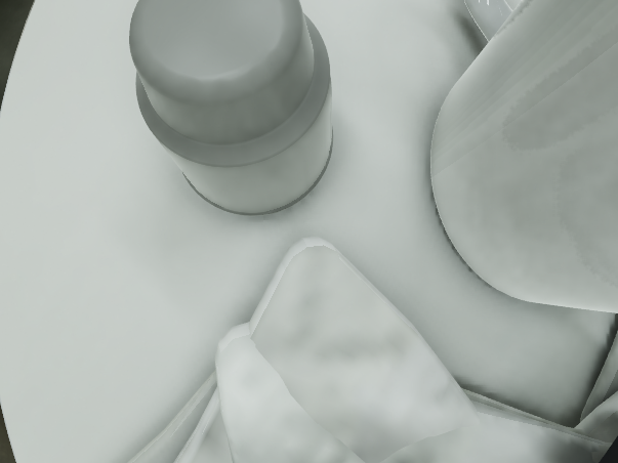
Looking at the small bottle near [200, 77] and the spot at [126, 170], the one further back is the spot at [126, 170].
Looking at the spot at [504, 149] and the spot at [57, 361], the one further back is the spot at [57, 361].
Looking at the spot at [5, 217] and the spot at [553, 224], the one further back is the spot at [5, 217].
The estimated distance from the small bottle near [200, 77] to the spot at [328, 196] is seventy-five millimetres.
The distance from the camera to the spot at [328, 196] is one hundred thirty millimetres.
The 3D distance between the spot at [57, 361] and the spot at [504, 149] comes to one hundred thirty-eight millimetres.
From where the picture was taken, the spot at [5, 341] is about one hundred twenty-four millimetres away.
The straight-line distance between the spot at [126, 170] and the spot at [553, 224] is one hundred seventeen millimetres.
